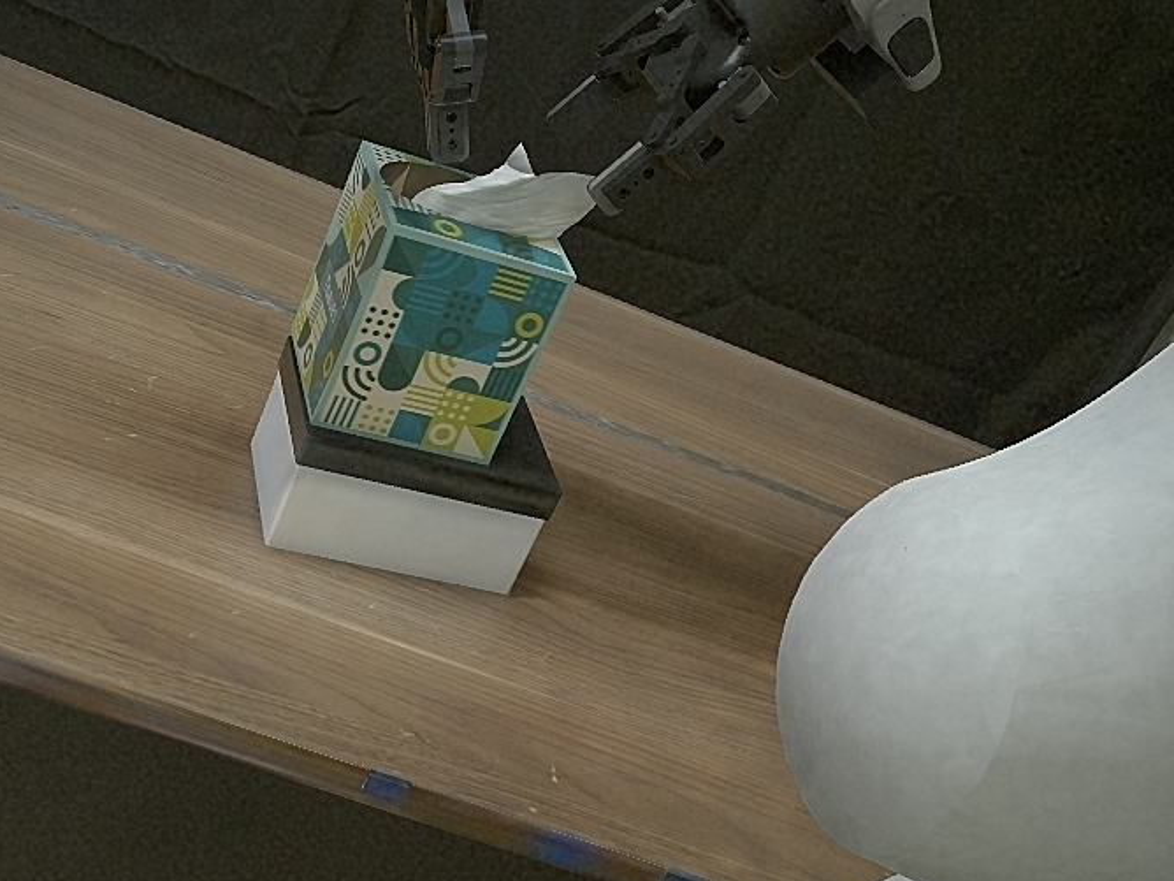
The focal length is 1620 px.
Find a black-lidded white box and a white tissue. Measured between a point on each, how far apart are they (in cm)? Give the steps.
Black-lidded white box: at (519, 463), depth ≈ 98.1 cm
White tissue: at (526, 213), depth ≈ 90.4 cm
Difference across the image ≈ 13.7 cm
Depth difference = 98.1 − 90.4 = 7.7 cm
Distance = √(difference across the image² + depth difference²) = √(13.7² + 7.7²) = 15.7 cm
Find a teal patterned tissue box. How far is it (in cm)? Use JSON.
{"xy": [385, 364], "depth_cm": 90.3}
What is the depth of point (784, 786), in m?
0.96
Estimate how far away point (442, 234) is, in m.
0.87
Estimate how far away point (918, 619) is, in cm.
36.1
